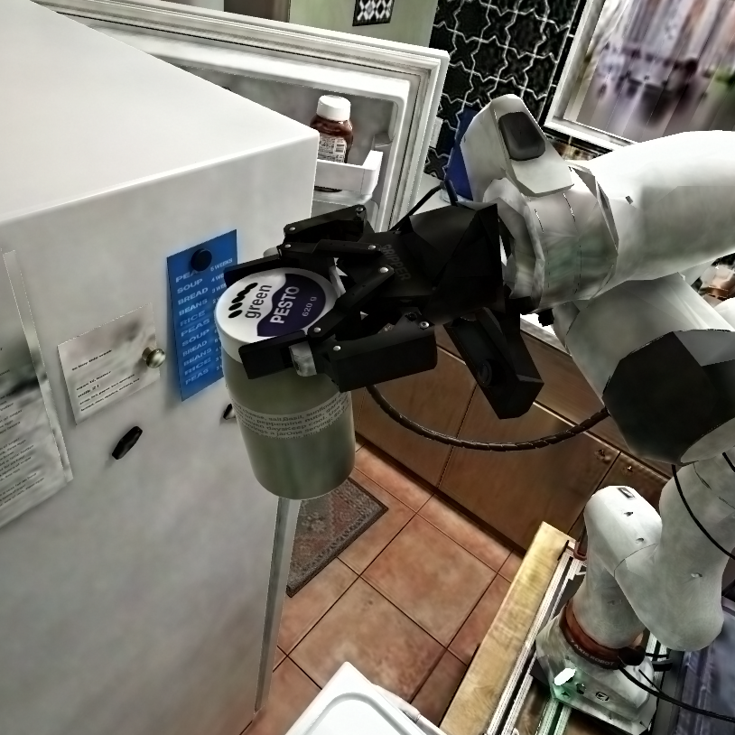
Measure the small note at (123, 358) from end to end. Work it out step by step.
Real span ≈ 8.6 cm
Opposite edges: (65, 385), (156, 344)
Span in pixels = √((156 - 65)² + (385 - 344)²) = 100 px
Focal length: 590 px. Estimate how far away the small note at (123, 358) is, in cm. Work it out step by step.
Distance = focal length × real span / span in pixels = 590 × 8.6 / 100 = 50.7 cm
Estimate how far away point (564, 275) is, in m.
0.342
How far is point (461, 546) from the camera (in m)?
2.128
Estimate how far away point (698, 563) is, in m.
0.802
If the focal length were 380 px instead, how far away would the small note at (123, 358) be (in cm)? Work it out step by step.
Distance = focal length × real span / span in pixels = 380 × 8.6 / 100 = 32.7 cm
